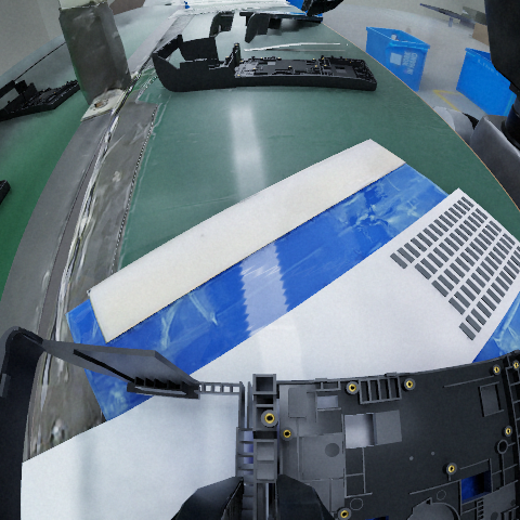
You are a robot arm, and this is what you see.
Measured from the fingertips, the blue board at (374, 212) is 13 centimeters away.
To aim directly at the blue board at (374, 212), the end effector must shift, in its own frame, up.
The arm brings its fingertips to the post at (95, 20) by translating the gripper 17 centimeters to the left, 30 centimeters up and 9 centimeters forward.
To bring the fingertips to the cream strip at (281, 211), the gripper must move 1 centimeter to the right, 9 centimeters up and 7 centimeters forward.
